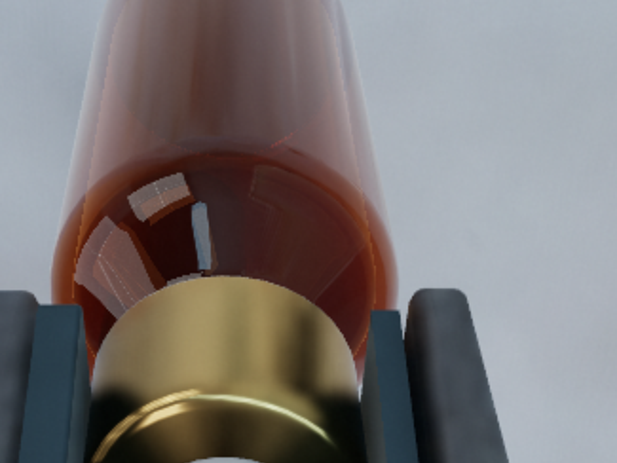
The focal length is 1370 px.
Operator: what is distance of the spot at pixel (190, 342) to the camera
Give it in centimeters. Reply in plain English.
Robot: It's about 9.6 cm away.
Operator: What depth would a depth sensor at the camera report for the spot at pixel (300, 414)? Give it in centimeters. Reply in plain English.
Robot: Looks like 9.2 cm.
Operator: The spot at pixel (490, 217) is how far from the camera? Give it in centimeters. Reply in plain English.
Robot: Around 34.1 cm.
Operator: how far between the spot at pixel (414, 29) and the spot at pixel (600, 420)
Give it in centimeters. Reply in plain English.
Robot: About 12.5 cm apart.
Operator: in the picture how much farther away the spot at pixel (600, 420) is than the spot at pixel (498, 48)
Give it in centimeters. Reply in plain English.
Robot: The gap is 5.4 cm.
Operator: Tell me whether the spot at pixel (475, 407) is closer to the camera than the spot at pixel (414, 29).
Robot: Yes
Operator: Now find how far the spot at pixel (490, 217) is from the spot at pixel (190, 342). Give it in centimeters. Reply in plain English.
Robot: approx 25.1 cm
